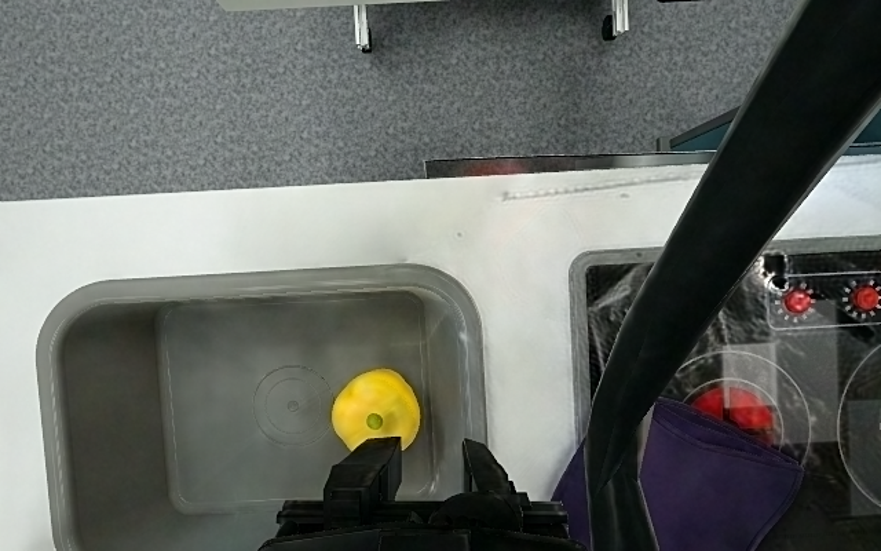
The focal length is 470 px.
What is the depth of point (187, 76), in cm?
86.4
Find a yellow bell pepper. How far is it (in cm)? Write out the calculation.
Pixel: (384, 408)
Opposite edges: (333, 409), (419, 409)
Span in the image = 419 - 333 = 86 px
True span ≈ 5.0 cm
Depth = focal length · true span / span in the image = 470 · 5.0 / 86 = 27.3 cm
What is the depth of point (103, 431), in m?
0.276
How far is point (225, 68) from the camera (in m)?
0.863
